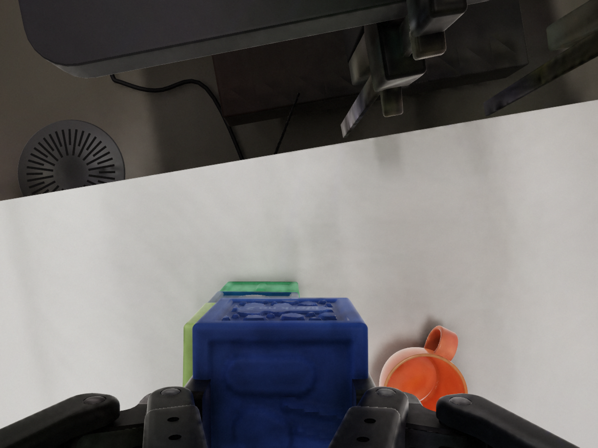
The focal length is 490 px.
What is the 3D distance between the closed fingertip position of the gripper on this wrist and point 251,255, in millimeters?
201

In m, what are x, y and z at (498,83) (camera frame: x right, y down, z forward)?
(0.418, -0.295, 1.030)

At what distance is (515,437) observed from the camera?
0.337ft

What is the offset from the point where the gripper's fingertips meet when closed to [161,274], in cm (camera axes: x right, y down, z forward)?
(-9.9, -1.9, 19.5)

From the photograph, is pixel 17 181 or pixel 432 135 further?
pixel 17 181

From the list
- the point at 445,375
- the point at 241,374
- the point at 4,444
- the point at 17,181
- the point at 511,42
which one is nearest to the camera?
the point at 4,444

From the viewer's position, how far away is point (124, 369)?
1.222 feet

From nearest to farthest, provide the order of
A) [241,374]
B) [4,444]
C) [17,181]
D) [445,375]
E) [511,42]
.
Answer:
[4,444], [241,374], [445,375], [511,42], [17,181]

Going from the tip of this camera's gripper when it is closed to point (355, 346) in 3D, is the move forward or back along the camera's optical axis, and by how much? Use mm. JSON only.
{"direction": "back", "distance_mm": 28}

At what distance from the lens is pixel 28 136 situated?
1015mm

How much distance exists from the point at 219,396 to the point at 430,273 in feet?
0.845

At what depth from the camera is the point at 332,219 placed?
373 mm

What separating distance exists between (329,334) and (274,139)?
0.902 meters

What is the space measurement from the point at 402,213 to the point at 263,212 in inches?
4.17

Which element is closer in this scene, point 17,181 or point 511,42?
point 511,42

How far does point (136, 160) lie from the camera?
1.020 m

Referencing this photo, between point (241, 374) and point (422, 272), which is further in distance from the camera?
point (422, 272)

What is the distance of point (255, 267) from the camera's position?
0.373m

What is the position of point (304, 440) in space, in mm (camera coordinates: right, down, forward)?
(2, 67, 150)

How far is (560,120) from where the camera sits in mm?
375

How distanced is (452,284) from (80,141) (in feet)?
2.896

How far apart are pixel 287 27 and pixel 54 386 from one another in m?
0.310

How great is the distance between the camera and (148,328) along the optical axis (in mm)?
372

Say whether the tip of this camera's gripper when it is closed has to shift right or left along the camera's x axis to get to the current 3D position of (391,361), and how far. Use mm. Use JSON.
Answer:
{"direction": "right", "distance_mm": 71}

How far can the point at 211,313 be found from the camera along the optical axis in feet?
0.545

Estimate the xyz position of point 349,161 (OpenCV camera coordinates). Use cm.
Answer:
(3.8, -4.8, 37.3)

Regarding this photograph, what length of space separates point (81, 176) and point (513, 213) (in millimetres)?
891
